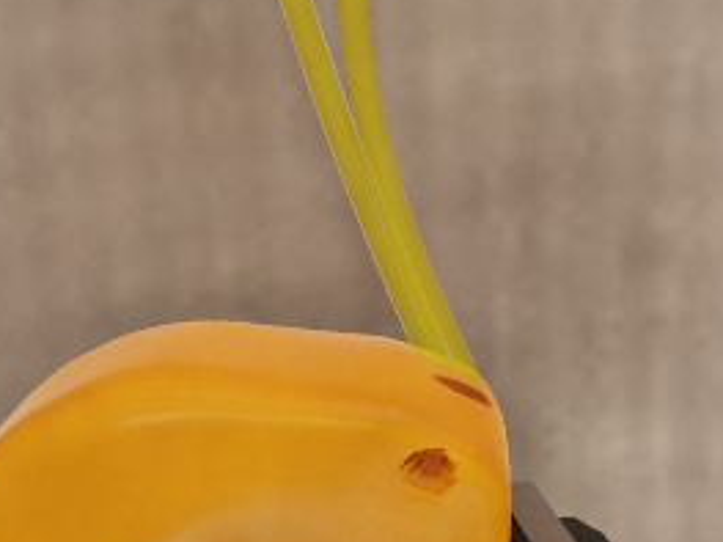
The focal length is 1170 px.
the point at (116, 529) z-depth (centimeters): 12.0
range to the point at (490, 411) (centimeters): 13.4
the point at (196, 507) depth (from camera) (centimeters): 12.0
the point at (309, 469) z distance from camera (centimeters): 12.2
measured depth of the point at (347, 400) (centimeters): 12.3
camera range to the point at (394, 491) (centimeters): 12.3
